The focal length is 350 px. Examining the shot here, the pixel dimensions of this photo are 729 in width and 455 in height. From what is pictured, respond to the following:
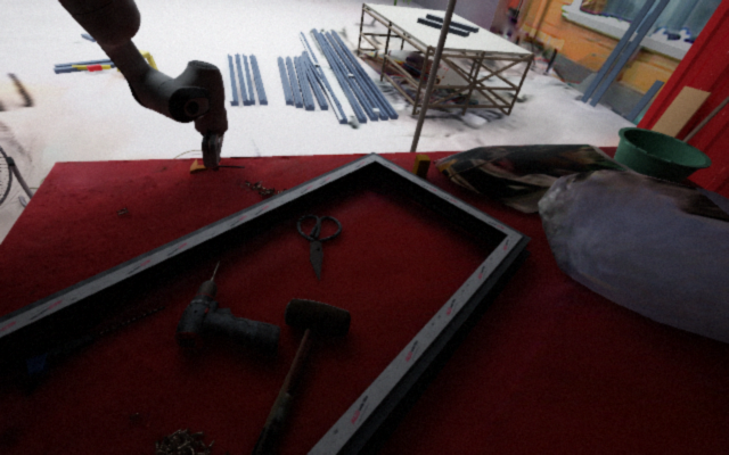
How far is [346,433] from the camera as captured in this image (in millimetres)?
506

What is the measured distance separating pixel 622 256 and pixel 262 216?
865 mm

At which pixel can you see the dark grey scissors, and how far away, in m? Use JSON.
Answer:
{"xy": [318, 250], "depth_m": 0.854}

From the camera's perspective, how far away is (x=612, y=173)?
3.200 feet

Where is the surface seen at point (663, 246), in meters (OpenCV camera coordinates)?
(0.714, 0.045, 0.833)

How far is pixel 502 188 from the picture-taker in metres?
1.13

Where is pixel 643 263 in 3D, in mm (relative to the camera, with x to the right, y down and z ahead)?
(648, 83, 811)

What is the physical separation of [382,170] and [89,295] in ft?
2.66

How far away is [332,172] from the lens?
3.422 ft

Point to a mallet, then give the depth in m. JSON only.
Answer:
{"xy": [317, 317], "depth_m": 0.655}

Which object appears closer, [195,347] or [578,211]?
[195,347]

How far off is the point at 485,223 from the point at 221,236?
688mm

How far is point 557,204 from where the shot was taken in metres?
1.00

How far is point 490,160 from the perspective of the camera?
1207 mm

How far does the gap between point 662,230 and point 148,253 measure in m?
1.19

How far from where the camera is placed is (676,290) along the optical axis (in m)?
0.81

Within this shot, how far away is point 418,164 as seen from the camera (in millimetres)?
1146

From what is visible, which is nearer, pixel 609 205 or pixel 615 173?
pixel 609 205

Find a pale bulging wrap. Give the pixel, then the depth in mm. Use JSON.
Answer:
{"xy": [607, 239], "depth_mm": 837}
